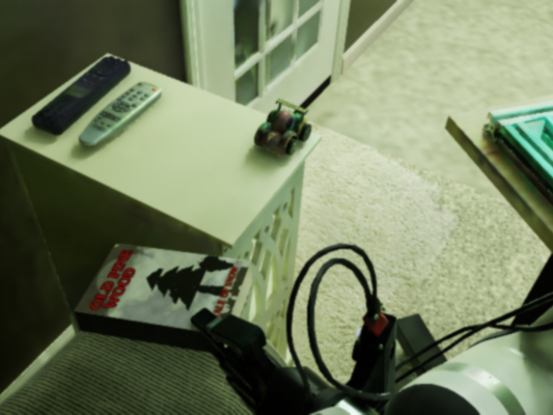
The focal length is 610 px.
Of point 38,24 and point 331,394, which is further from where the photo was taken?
point 38,24

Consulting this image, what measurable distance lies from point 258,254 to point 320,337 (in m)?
0.672

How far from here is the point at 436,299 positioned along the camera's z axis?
1.652 meters

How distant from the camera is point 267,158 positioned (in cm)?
90.1

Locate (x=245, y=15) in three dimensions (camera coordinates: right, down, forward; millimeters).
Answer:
(-81, -498, 1587)

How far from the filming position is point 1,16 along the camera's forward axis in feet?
3.140

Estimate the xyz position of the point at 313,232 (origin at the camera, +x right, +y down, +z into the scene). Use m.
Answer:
(0.109, 0.074, 1.794)

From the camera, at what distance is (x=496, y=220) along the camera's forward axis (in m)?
1.865

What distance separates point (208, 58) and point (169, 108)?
0.576m

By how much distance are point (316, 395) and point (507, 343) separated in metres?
0.163

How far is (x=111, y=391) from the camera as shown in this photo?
0.705 metres

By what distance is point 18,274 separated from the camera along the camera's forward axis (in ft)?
4.051

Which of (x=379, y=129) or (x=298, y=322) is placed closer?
(x=298, y=322)

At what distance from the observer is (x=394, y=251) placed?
1.760 meters

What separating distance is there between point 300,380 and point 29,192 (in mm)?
636

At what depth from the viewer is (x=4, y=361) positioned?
1.310 meters

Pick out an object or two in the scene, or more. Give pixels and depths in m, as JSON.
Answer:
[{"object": "silver remote control", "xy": [118, 118], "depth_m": 0.916}, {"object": "book", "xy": [156, 293], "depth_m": 0.669}, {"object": "toy car", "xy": [282, 132], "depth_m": 0.892}, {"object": "dark remote control", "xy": [78, 97], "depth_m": 0.953}]

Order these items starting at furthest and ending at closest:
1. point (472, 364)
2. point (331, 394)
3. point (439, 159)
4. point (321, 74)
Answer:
point (321, 74) → point (439, 159) → point (331, 394) → point (472, 364)
